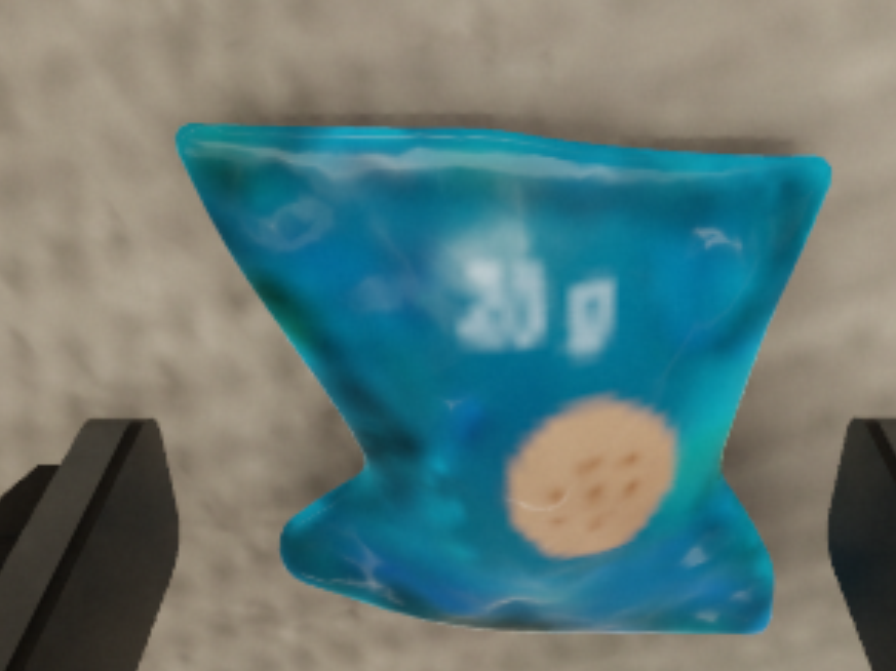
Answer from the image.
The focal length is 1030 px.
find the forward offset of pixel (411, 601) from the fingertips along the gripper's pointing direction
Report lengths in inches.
0.2 in or so.

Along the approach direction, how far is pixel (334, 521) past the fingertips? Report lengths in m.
About 0.006 m, forward only.

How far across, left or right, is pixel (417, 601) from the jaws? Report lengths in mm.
For pixel (417, 601): 12 mm to the left.

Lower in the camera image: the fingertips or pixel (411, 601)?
Pixel (411, 601) is lower in the camera image.

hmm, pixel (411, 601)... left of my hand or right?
Left.

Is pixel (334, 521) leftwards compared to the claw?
Yes

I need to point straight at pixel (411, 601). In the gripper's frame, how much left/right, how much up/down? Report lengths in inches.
You'd move 0.5 in to the left and 1.2 in down.

